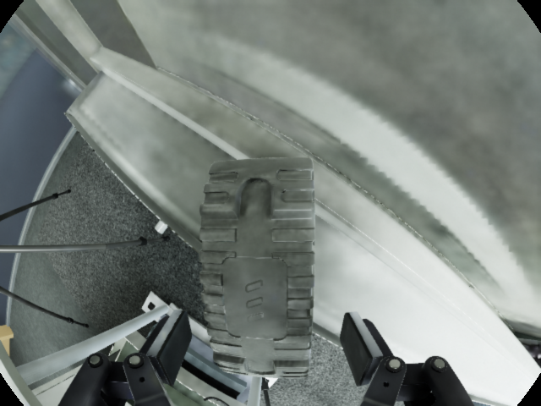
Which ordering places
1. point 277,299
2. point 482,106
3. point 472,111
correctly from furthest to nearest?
point 472,111, point 482,106, point 277,299

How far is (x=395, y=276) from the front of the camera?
0.158 m

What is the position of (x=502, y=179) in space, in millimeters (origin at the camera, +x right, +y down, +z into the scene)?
(452, -45, 254)

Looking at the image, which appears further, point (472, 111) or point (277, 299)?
point (472, 111)

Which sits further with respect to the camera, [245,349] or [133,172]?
[133,172]

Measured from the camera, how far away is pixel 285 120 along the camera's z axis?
677mm

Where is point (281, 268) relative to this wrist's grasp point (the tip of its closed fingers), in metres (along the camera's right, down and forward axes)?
(0.007, -0.037, -0.026)

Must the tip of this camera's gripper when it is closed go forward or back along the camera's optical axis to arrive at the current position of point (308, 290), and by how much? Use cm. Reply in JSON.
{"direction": "back", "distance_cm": 2.8}

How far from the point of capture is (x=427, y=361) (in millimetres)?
55

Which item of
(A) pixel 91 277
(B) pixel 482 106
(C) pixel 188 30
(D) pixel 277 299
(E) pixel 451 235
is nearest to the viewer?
(D) pixel 277 299

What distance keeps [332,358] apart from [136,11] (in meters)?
1.538

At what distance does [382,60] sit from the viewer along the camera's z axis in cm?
27.7

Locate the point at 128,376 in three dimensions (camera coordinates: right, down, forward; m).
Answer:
(-0.052, 0.063, 0.050)

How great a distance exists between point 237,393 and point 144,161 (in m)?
0.881

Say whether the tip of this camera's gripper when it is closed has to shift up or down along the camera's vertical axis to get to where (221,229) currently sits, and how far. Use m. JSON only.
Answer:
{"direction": "up", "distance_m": 0.053}

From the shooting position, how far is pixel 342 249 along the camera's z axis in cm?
16.2

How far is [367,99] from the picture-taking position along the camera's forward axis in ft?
1.251

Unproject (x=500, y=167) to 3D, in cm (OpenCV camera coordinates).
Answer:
(42.7, -6.5, 24.3)

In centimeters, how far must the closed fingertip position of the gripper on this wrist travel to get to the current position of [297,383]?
92.5

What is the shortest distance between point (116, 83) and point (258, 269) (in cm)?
27.5

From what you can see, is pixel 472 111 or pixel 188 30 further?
pixel 188 30

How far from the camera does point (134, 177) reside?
17.1 centimetres

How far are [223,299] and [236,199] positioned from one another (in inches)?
1.84

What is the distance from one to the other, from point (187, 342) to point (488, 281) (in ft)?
3.489

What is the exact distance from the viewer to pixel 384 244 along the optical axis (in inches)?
5.34

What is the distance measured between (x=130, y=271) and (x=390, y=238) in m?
0.992

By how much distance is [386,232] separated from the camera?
13.7 centimetres
